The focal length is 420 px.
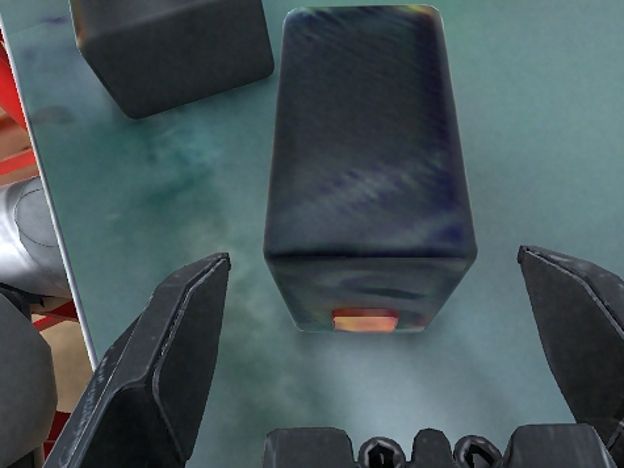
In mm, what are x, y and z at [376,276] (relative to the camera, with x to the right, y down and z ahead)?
(18, 12, 117)

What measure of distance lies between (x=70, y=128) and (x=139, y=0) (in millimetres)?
86

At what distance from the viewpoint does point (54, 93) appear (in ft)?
0.84

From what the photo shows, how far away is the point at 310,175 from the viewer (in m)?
0.11

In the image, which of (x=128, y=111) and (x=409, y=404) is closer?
(x=409, y=404)

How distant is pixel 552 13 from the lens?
25.6cm

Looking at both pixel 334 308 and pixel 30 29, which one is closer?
pixel 334 308

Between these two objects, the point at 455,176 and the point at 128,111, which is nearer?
the point at 455,176

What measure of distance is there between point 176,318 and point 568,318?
8.5 cm

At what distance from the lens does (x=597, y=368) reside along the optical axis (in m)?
0.08

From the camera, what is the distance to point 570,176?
8.12 inches

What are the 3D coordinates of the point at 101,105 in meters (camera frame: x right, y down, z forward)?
(-0.120, -0.074, 0.249)

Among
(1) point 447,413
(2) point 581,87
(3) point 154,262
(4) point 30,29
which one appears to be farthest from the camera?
(4) point 30,29

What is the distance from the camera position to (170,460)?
0.283 ft

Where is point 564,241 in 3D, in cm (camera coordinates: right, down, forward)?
(11.7, 0.3, 19.2)

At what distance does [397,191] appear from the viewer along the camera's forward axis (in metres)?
0.11

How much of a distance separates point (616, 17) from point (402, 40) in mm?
209

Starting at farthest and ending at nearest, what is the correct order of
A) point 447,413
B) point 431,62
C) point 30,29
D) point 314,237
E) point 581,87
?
point 30,29 → point 581,87 → point 447,413 → point 431,62 → point 314,237

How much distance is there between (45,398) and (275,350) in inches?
6.92

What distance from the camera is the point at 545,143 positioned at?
21.6 cm

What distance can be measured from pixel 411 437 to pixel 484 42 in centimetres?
22.1

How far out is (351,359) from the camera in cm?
17.7

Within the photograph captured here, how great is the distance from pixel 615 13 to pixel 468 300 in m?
0.21
